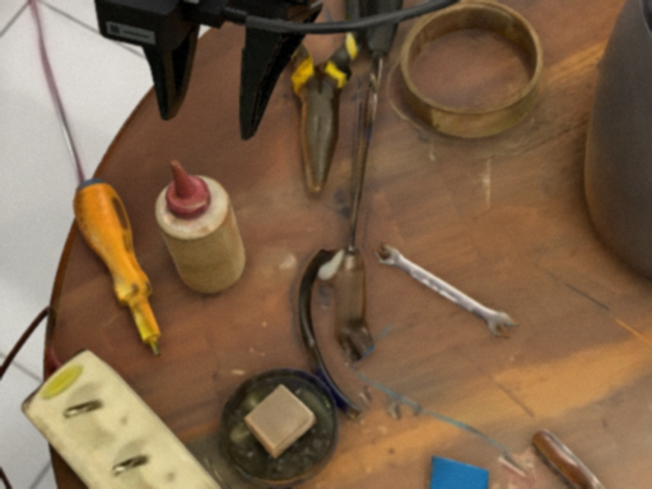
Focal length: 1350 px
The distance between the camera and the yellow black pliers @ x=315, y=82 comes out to 86.1 cm.
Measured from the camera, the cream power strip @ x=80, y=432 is 75.4 cm away.
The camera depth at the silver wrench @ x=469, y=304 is 79.9 cm.
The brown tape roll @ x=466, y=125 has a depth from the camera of 83.4 cm.
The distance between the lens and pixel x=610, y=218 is 77.5 cm.
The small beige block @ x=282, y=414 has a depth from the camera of 75.2 cm.
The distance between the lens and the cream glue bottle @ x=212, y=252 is 77.3 cm.
